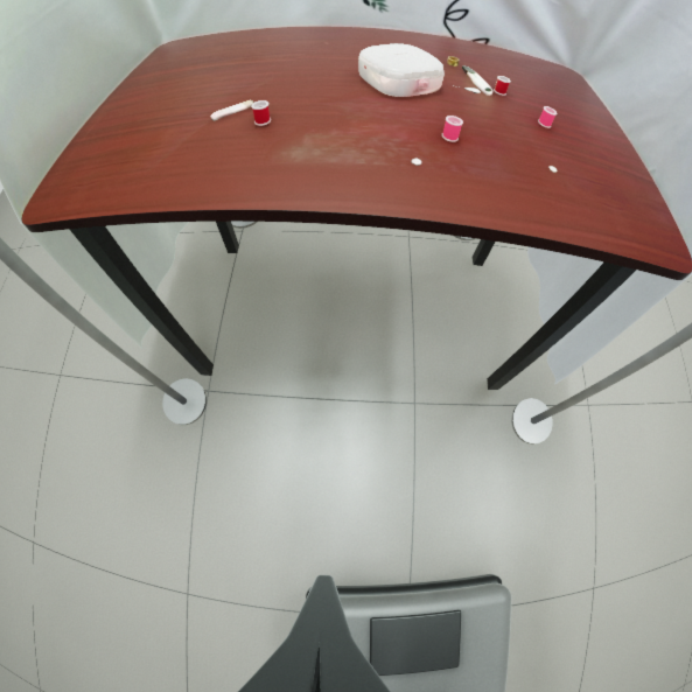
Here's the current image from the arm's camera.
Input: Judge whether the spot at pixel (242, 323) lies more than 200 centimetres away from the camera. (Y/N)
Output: N
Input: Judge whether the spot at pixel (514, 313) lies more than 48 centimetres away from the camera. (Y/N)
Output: Y
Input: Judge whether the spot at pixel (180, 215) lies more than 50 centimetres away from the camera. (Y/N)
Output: N
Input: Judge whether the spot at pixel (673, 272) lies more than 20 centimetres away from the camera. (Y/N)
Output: Y
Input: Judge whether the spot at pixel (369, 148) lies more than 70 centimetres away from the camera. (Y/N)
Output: N
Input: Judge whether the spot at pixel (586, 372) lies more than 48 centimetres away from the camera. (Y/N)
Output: Y
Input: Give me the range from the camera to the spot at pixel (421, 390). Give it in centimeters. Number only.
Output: 106.0
